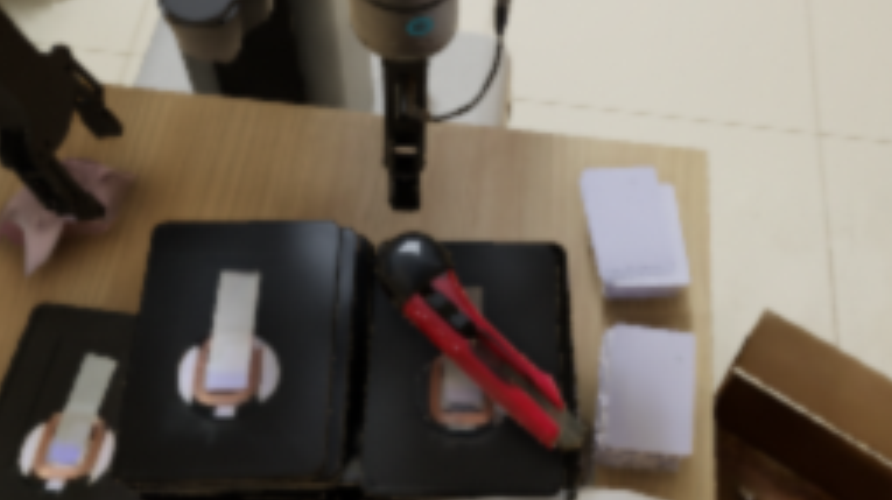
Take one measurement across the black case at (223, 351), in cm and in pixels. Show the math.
True span ≈ 10.1 cm
Endpoints: (133, 346), (331, 359)
Span in pixels = sqrt((331 - 133)^2 + (359 - 346)^2) = 198 px
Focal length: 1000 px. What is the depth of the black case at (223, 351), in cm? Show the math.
Depth = focal length * true span / span in pixels = 1000 * 10.1 / 198 = 51.0 cm
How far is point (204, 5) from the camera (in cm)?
43.4
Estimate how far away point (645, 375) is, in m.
0.640
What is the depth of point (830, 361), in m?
1.361
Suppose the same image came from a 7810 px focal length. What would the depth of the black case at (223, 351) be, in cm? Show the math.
Depth = focal length * true span / span in pixels = 7810 * 10.1 / 198 = 398.4 cm
